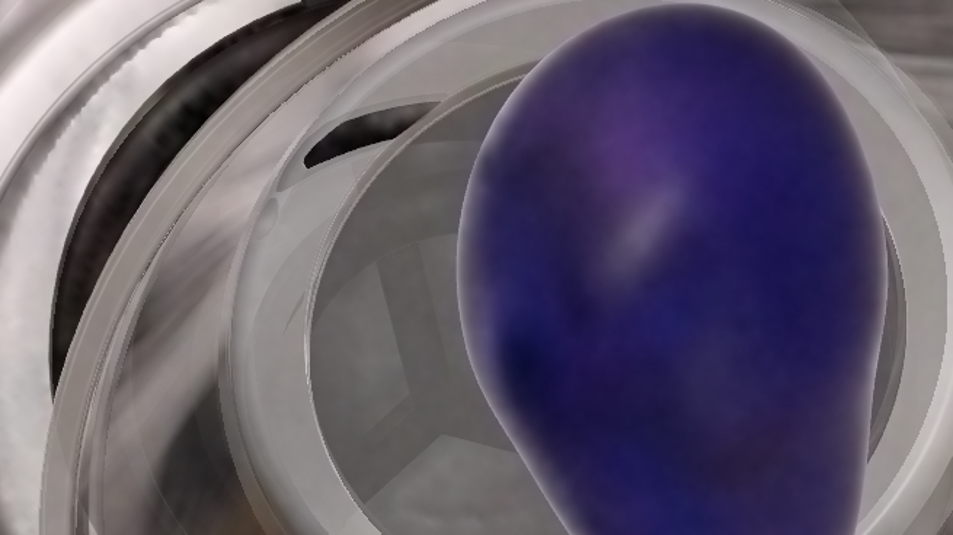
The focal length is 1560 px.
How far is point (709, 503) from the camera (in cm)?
14.0
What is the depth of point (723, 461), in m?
0.136
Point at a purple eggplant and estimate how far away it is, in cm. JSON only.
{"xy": [738, 214], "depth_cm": 12.6}
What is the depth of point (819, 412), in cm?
13.6
